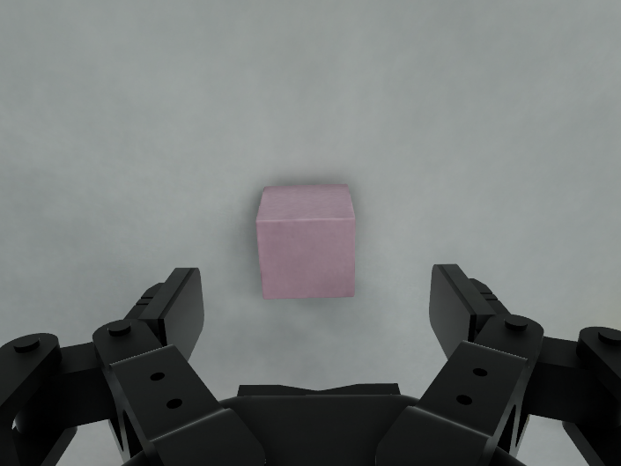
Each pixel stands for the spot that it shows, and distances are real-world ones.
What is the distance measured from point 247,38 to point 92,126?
0.230 ft

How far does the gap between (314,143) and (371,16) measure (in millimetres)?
50

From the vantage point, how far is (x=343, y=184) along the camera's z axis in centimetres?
19.2

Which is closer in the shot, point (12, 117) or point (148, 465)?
point (148, 465)

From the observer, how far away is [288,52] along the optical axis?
17.0cm

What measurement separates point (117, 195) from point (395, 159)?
0.382 feet

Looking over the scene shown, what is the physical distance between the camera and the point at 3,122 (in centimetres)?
18.1

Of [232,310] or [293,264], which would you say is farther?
[232,310]

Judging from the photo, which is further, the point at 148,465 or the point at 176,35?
the point at 176,35

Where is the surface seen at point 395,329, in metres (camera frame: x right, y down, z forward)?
(0.042, 0.047, 0.228)

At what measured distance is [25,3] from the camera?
0.163 m

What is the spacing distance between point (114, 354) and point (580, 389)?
0.330ft

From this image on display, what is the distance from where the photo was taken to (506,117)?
0.182 meters

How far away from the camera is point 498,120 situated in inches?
7.16

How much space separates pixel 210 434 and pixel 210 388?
0.193 metres

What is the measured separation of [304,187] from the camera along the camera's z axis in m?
0.190

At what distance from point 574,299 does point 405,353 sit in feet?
0.277

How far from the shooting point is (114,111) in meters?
0.180

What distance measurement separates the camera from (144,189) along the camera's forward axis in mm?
194

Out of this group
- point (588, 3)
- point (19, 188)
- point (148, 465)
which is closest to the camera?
point (148, 465)

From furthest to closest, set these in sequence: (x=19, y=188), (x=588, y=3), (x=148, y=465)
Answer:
(x=19, y=188)
(x=588, y=3)
(x=148, y=465)

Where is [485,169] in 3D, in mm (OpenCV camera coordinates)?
(72, -26, 191)

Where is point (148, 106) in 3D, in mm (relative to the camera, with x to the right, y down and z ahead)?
(-62, -49, 179)
